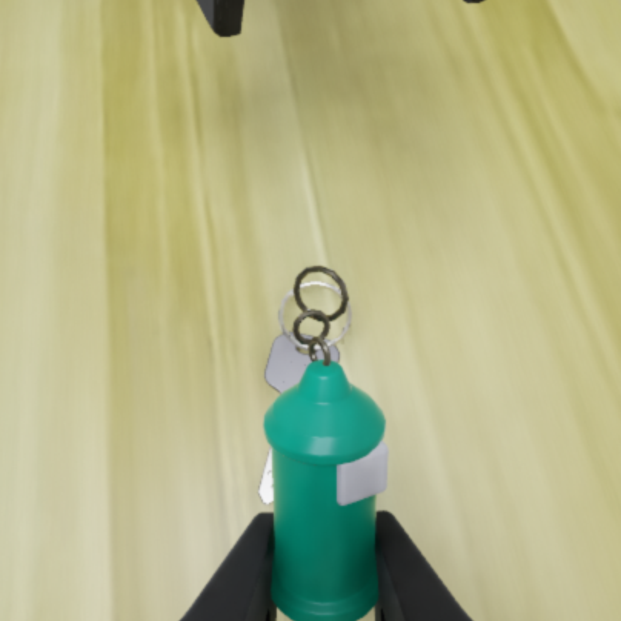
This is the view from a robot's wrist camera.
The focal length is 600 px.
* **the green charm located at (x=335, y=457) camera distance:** 3.2 in.
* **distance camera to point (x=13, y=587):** 8.0 in.
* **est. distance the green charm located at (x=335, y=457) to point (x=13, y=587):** 6.8 in.
